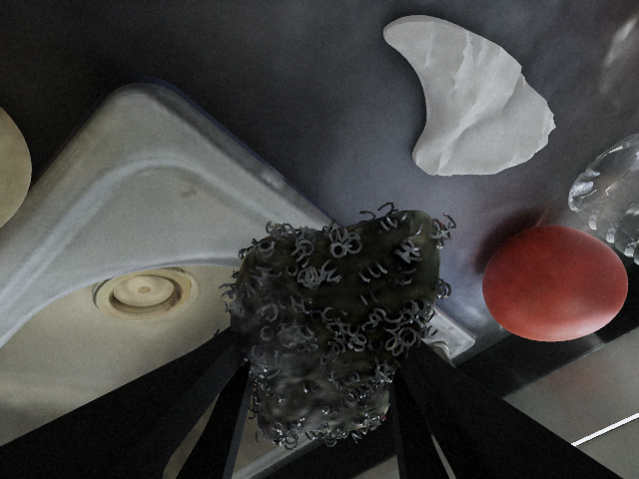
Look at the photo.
Please tell me the depth of the dark grey scourer near (349, 287) as seen from the camera. Roughly is fine. Depth: 8 centimetres.
distance camera the crumpled white tissue near (482, 110)
Roughly is fine. Looks like 13 centimetres.
Which is the far one, the point at (580, 340) or the red tomato near (590, 278)? The more distant is the point at (580, 340).
distance from camera to the point at (18, 397)? Roughly is fine. Roughly 41 centimetres from the viewpoint.
Guess how far the point at (487, 109) is from the lens. Roughly is fine. 13 centimetres.
how far past the point at (374, 172) is the point at (493, 217), depth-wise
Roughly is fine. Approximately 6 centimetres.
Looking at this photo, what's the depth of the point at (201, 266)? Roughly is fine. Somewhere near 38 centimetres.
